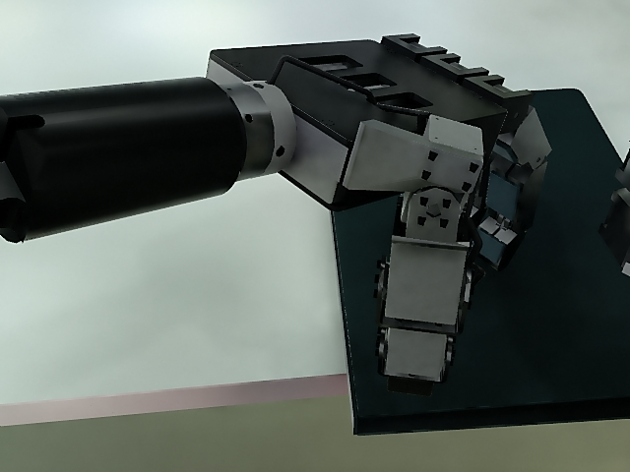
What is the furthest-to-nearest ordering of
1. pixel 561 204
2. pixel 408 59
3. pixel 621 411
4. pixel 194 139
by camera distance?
pixel 561 204 > pixel 621 411 > pixel 408 59 > pixel 194 139

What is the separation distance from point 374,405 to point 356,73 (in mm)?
202

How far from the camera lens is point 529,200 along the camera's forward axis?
47.1 cm

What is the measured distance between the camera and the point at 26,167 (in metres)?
0.233

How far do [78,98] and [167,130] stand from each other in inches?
1.29

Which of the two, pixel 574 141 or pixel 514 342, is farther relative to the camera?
pixel 574 141

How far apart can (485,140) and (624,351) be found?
0.193 m

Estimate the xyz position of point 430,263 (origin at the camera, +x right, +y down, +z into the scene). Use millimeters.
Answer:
(51, 12, 321)

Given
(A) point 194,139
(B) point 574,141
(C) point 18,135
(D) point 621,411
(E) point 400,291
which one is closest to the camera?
(C) point 18,135

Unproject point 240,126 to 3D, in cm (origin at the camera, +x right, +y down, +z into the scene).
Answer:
(-3.0, -4.5, 29.9)

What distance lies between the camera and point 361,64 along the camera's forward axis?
387 mm

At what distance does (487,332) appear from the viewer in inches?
19.13

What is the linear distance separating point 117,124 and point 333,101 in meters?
0.110

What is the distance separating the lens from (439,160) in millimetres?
289

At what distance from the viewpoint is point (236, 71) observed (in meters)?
0.338

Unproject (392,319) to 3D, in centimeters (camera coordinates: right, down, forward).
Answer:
(3.7, 4.0, 35.0)

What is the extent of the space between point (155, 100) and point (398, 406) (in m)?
0.260

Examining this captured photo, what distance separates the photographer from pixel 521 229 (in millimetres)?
488

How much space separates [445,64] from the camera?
0.407 meters

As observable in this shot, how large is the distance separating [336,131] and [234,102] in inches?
1.69

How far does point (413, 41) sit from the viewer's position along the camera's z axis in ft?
1.450

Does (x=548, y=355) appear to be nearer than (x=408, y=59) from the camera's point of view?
No

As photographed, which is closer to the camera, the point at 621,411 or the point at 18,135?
the point at 18,135
